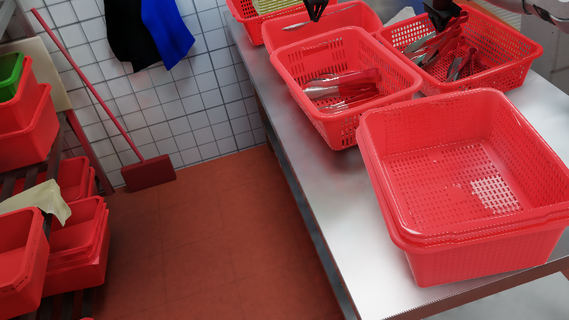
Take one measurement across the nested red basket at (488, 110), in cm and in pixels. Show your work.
Physical size ~ 34.2 cm
Edges: (378, 178), (548, 144)
Size in the image = sqrt((548 - 378)**2 + (178 - 144)**2) = 173 px
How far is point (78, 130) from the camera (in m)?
2.623
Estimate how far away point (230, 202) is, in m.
2.657
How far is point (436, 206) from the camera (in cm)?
116.5
